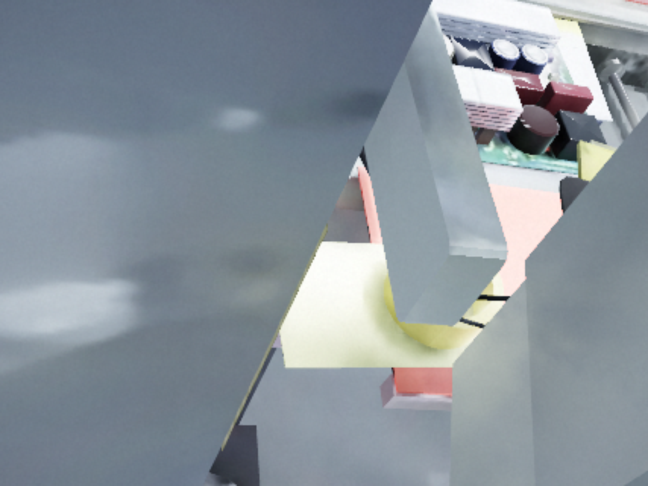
Q: Give me the depth of the spot at (x=266, y=292). I need it in centimeters.
A: 49.4 centimetres
Q: So which is further, the spot at (x=563, y=72) or the spot at (x=572, y=410)?
A: The spot at (x=563, y=72)
Q: What depth would a depth sensor at the camera report for the spot at (x=442, y=94) in centimeters?
A: 39.5 centimetres
Q: How far is the spot at (x=487, y=17) from me, looking through this camera in centimeters?
A: 91.9 centimetres
Q: Relative to the camera, is the spot at (x=622, y=111) nearer than the spot at (x=69, y=190)?
A: No
